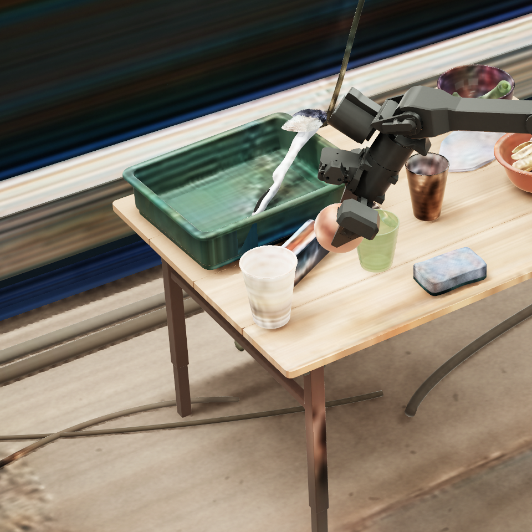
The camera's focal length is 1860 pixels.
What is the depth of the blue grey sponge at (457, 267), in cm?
305.6
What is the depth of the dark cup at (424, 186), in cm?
311.7
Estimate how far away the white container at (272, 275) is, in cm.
291.3
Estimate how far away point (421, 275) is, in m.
3.00
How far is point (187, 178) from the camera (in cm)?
325.7
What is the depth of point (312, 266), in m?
3.06
